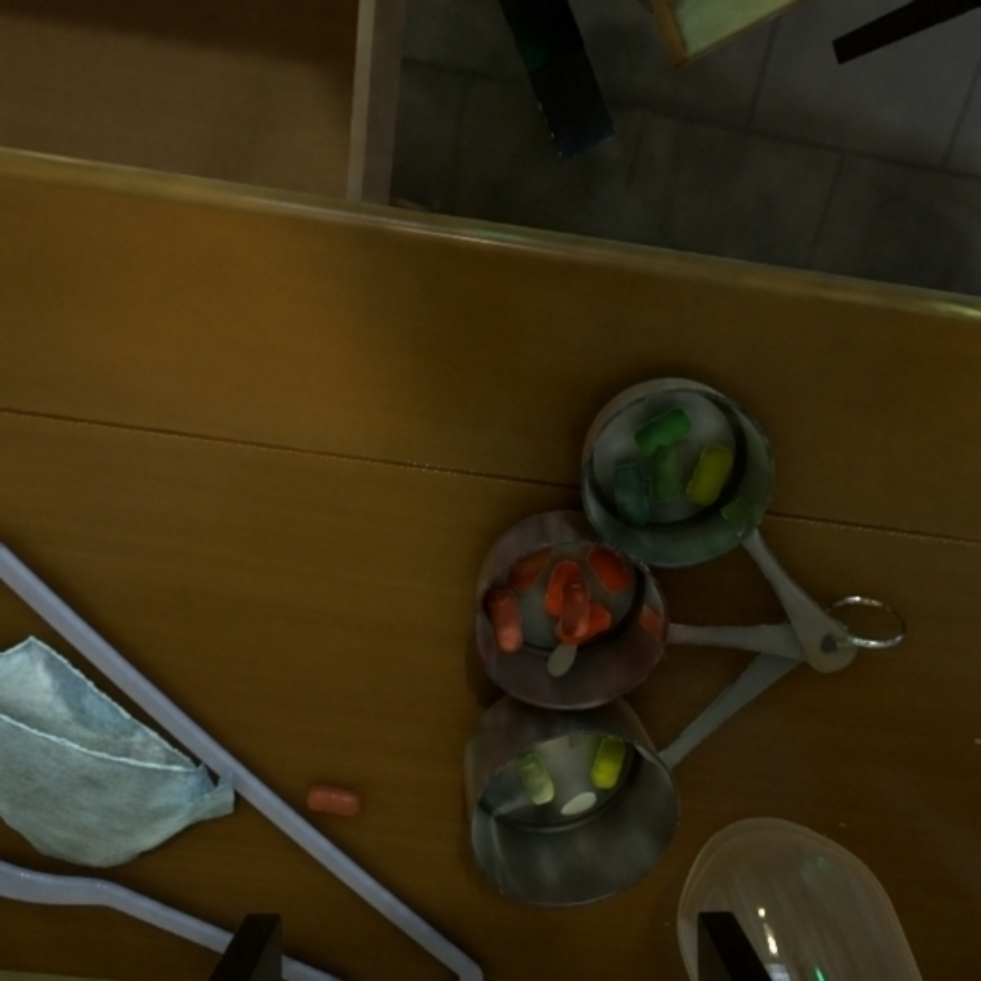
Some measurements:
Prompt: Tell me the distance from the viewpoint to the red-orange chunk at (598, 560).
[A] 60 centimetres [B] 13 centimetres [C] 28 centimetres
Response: [C]

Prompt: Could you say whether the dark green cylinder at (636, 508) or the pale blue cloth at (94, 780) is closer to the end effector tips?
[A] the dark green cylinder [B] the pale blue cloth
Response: [A]

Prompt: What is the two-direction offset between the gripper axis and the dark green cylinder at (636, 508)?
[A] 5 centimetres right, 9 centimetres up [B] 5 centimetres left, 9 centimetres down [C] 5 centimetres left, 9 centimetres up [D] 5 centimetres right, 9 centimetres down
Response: [A]

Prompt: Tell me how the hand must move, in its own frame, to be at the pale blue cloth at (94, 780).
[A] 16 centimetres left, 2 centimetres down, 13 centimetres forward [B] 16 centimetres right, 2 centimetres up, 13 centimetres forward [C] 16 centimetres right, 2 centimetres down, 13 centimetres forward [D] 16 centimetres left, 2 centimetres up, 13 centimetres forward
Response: [A]

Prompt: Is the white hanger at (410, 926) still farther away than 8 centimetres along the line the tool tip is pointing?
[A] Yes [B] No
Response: [A]

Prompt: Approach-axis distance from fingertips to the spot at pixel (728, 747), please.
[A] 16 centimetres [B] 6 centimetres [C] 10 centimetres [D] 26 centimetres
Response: [A]

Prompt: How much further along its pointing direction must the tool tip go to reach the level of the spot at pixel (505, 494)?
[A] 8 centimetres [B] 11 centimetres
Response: [B]

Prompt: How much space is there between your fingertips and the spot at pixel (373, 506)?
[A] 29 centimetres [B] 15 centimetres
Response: [B]

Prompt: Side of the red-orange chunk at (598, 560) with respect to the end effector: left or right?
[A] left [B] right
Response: [B]

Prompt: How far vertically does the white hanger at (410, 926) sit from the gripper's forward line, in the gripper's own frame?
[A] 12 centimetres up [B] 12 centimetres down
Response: [B]

